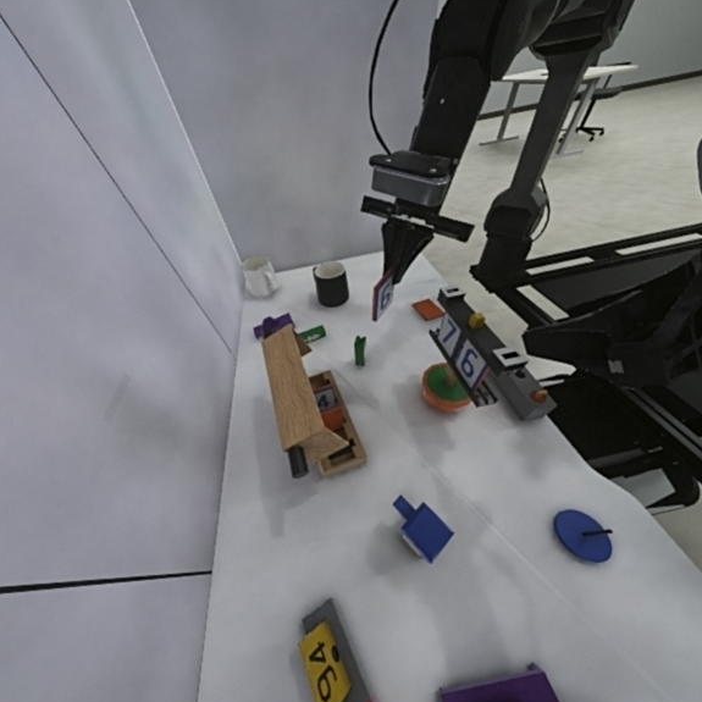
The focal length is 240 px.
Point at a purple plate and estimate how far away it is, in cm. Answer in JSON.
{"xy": [517, 700], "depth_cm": 22.8}
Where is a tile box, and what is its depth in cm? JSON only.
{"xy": [322, 451], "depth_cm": 30.8}
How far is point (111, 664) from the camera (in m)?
0.194
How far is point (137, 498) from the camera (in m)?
0.248
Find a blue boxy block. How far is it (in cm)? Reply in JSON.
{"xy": [429, 528], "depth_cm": 27.1}
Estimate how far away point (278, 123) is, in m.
0.588
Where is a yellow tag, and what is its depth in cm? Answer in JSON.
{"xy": [329, 683], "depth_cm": 23.7}
